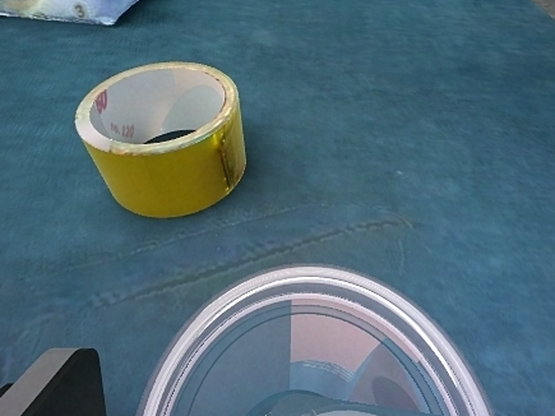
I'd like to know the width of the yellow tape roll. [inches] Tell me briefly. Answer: The yellow tape roll has a width of 3.2 inches.
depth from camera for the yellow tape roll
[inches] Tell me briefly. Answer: The range from the camera to the yellow tape roll is 9.8 inches.
